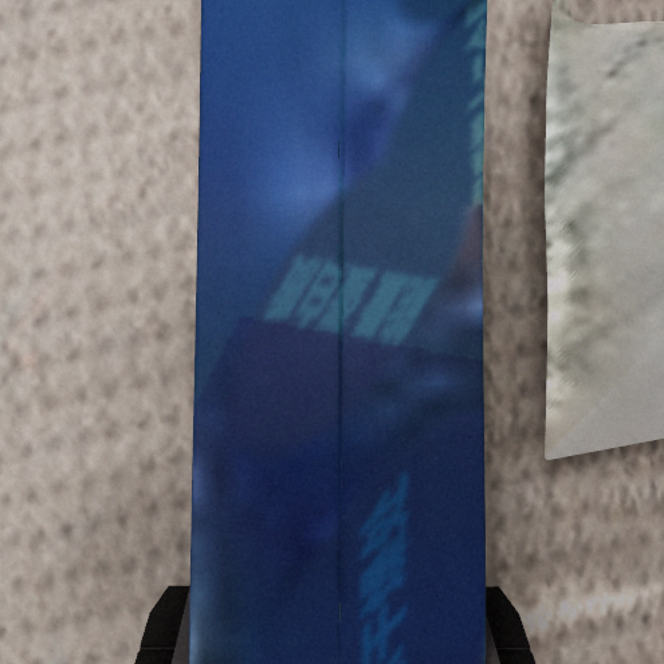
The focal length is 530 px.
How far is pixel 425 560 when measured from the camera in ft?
0.26

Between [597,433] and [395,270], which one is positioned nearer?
[395,270]

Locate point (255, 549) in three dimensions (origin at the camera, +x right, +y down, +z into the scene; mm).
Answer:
(-11, 30, 78)

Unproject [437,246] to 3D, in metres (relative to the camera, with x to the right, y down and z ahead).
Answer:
(0.015, -0.012, 0.073)

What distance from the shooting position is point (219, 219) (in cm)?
7.1

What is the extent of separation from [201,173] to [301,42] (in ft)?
0.07

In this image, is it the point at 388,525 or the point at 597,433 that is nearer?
the point at 388,525

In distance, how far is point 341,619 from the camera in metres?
0.08

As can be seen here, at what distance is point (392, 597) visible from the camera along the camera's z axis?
81 mm

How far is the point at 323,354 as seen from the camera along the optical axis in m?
0.07

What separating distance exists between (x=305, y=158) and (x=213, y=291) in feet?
0.07

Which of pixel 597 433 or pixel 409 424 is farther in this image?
pixel 597 433

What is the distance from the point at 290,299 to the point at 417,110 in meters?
0.03

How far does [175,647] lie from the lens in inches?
3.66

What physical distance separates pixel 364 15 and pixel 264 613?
8.5 centimetres

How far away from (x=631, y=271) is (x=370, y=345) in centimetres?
7.4

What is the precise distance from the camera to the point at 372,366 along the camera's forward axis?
75 mm

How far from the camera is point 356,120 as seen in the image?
0.230 ft

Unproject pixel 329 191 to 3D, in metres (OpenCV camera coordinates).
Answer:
(0.000, -0.019, 0.071)

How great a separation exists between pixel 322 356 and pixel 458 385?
0.02 m

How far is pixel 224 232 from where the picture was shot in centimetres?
7.2
